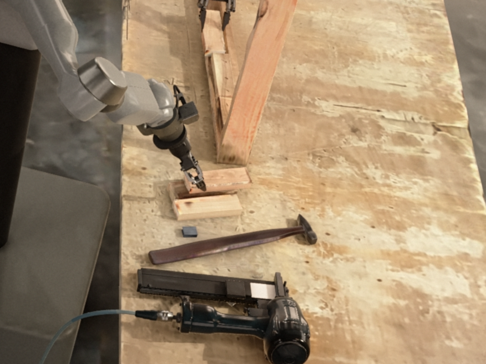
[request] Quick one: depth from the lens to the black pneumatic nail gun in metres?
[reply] 3.45 m.
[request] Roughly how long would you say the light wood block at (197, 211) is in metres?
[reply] 0.16 m.
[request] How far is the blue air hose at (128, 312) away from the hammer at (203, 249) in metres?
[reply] 0.29 m.
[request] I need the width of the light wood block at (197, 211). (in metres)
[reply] 0.05 m.
